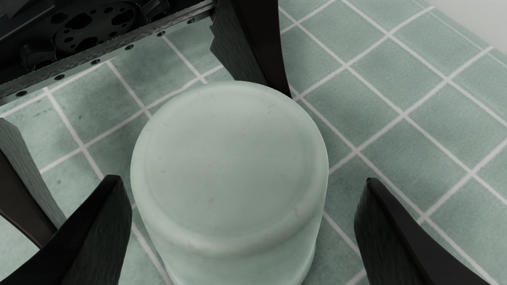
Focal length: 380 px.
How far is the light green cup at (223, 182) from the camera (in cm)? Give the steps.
Physical span: about 5.7 cm
Edges: (130, 182), (327, 182)
Span in the image = 327 - 130 = 197 px
Depth = focal length * physical span / span in the image = 380 * 5.7 / 197 = 11.0 cm
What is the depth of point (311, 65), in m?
0.241
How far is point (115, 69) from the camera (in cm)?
23.6
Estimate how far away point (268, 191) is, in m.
0.109
